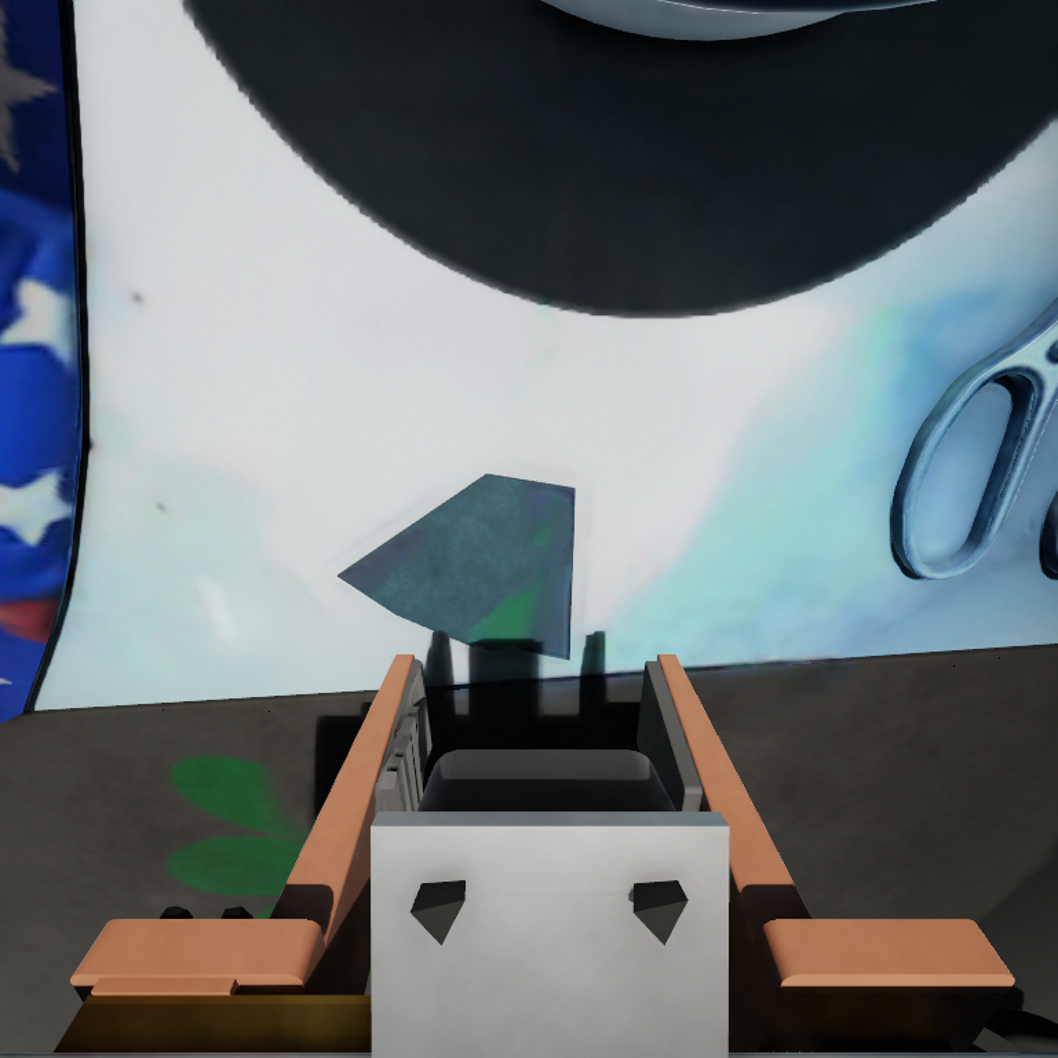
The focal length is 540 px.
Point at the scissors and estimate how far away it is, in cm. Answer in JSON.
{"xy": [1032, 382], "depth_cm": 17.0}
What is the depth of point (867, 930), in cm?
6.7
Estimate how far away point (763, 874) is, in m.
0.079
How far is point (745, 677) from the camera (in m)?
0.223
